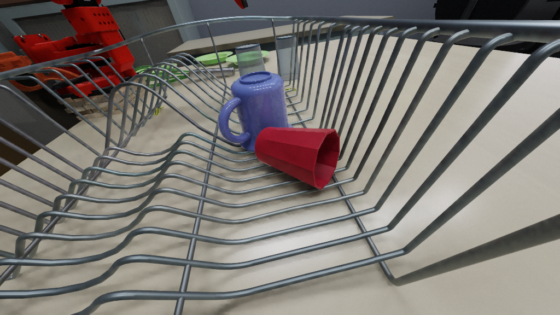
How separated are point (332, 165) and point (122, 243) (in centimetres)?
13.1

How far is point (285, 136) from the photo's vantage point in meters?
0.121

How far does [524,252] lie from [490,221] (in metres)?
0.017

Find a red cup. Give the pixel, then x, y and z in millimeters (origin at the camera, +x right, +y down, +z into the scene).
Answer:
(303,162), at (14, 3, 106)

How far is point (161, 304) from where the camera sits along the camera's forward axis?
88 millimetres

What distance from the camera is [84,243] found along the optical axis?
121 millimetres

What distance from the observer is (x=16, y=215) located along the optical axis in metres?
0.149

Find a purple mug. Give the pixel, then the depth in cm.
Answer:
[266,97], 13.9 cm

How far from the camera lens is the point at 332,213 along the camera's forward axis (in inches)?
4.55

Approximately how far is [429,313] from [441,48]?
109 millimetres

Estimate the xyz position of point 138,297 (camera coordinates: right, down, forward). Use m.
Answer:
(-0.052, 0.052, 0.064)

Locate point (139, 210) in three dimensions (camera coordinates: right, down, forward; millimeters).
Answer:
(-86, 33, 106)

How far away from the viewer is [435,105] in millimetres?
203

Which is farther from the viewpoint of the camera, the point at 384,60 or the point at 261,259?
the point at 384,60

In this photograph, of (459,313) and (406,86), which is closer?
(459,313)

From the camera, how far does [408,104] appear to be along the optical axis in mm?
212

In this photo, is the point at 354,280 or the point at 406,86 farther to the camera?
the point at 406,86

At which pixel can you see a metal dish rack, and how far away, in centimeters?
[546,233], 3.0 centimeters

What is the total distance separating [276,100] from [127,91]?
0.468 feet

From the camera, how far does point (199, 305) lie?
0.283 feet
